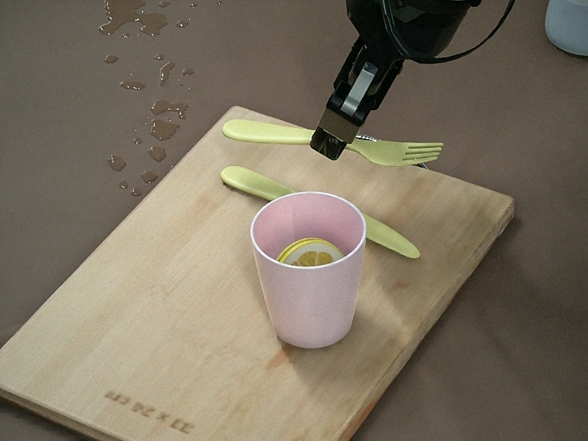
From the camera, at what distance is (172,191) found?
1411mm

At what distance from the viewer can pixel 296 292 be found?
1.237 meters

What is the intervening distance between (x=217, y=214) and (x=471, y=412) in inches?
9.93

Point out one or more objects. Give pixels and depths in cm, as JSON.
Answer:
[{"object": "yellow knife", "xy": [265, 185], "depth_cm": 140.2}, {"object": "pink cup", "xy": [305, 295], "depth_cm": 123.7}, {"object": "yellow fork", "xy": [393, 155], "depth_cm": 134.5}]

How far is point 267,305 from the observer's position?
50.20 inches

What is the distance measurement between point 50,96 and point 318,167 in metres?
0.243

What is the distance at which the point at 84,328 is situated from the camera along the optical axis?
1307 mm

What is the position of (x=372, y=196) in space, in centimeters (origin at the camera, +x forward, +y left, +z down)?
(139.9, -5.7, -1.8)

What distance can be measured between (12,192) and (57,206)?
0.039 meters

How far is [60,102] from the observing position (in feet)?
5.001

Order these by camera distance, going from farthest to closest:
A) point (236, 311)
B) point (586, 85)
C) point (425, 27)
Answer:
point (586, 85) → point (236, 311) → point (425, 27)

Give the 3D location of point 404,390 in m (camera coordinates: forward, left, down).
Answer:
(1.275, -0.073, 0.113)

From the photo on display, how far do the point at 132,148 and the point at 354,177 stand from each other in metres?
0.182

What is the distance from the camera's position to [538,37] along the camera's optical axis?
1567mm

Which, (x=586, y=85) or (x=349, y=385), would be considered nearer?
(x=349, y=385)

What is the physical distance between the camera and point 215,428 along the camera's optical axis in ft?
4.045

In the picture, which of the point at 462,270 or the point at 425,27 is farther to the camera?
the point at 462,270

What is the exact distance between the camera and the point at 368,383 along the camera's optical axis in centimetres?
125.8
